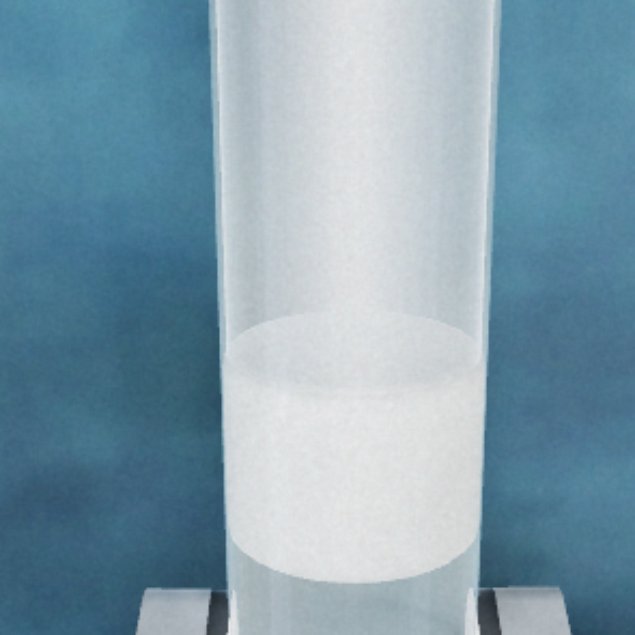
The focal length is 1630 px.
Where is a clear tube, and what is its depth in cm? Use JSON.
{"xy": [317, 3], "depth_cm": 9.5}
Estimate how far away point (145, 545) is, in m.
0.152
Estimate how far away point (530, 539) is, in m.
0.151
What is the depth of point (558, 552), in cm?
15.2
